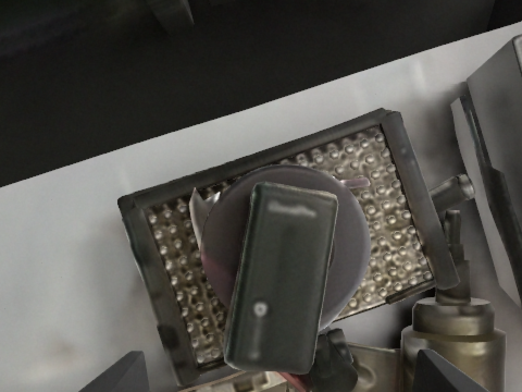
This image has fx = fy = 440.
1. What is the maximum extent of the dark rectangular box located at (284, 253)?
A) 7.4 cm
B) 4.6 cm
A)
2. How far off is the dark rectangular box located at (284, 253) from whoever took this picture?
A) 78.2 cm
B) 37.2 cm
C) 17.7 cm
C)
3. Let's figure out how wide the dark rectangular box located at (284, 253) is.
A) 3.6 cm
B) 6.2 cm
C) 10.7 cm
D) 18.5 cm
A)
